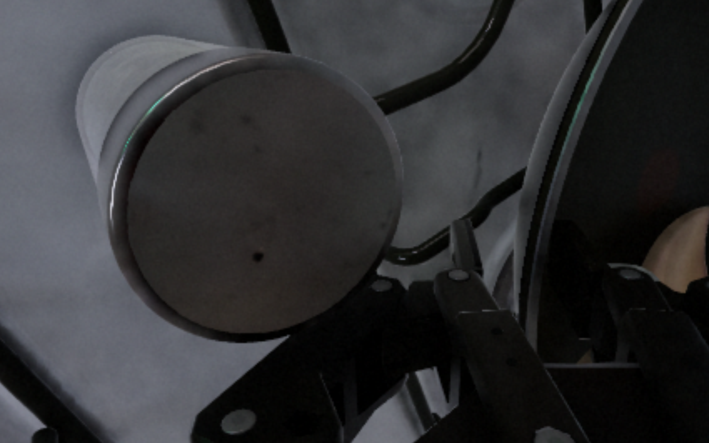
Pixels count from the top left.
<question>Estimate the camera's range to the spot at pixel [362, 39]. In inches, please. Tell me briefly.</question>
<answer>In this image, the depth of the spot at pixel [362, 39] is roughly 7.9 in.</answer>
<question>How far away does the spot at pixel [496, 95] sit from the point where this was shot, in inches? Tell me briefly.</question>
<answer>Looking through the camera, the spot at pixel [496, 95] is about 9.5 in away.</answer>
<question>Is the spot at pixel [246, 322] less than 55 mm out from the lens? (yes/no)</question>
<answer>No.</answer>
